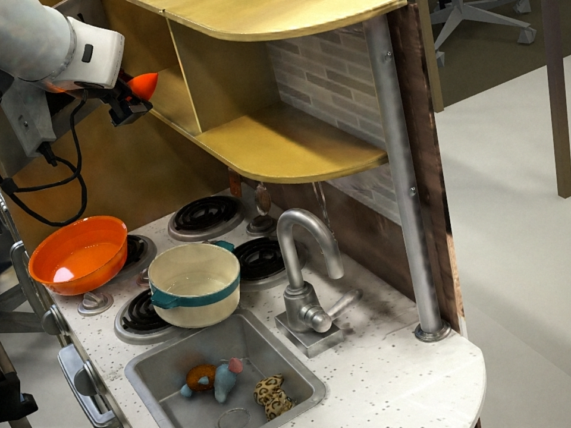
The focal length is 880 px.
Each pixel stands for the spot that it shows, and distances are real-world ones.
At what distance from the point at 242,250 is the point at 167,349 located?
0.214 metres

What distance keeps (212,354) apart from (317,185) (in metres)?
0.283

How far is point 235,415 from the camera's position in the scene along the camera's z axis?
113.2cm

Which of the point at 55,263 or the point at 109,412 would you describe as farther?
the point at 55,263

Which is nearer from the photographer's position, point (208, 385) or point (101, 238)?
point (208, 385)

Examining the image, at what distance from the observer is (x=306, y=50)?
3.441 feet

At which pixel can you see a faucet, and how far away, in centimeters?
(293, 316), 109.5 centimeters

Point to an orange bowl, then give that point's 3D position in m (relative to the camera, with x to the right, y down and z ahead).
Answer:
(90, 263), at (-0.306, 0.077, 1.383)

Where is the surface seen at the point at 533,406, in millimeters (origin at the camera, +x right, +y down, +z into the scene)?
(487, 378, 1714)

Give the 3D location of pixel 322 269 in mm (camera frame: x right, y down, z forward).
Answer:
(52, 80, 1256)

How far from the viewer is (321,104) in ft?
3.531

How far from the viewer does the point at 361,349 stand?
1.077 metres

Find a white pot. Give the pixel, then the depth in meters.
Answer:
(213, 278), 1.263 meters

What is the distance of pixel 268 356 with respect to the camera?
114.3cm

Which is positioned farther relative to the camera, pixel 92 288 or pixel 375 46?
pixel 92 288

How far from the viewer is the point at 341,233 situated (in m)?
1.260

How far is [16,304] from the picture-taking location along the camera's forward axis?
7.671ft

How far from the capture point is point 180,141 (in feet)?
4.871

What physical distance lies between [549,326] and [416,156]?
1.076 meters

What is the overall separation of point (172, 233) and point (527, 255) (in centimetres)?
106.9
